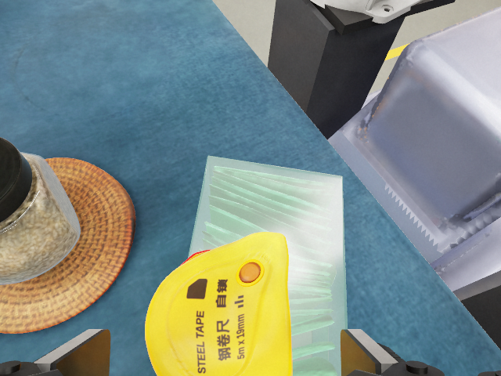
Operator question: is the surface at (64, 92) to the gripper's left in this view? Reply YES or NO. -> YES
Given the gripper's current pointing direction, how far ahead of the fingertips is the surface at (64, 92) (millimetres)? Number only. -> 230
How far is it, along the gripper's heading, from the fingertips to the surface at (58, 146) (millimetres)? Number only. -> 202
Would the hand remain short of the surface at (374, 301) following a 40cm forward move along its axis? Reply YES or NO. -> NO
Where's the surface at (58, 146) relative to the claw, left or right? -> left
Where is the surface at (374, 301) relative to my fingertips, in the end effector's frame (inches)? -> right 4.4; down 0.5; forward 6.4
